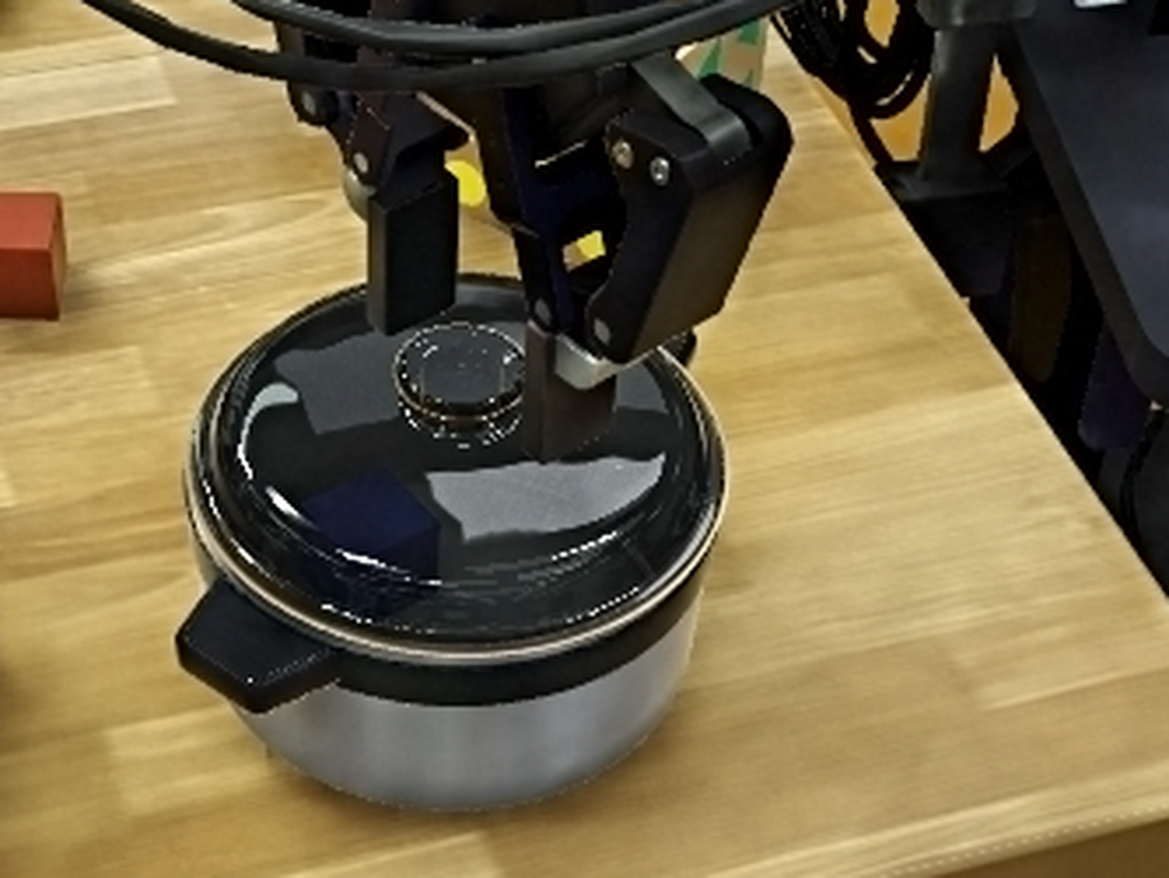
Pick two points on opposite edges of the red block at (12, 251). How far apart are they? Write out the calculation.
Physical size: about 3.4 cm
Edges: (9, 318), (15, 193)
Apparent size = sqrt((15 - 9)^2 + (318 - 193)^2) = 125 px
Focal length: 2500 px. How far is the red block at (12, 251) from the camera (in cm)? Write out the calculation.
Distance = focal length * physical size / apparent size = 2500 * 3.4 / 125 = 68.0 cm
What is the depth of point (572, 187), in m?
0.50
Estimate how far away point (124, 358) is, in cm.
68.8
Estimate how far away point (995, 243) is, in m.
0.80
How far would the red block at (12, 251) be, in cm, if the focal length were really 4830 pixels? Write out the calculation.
Distance = focal length * physical size / apparent size = 4830 * 3.4 / 125 = 131.4 cm
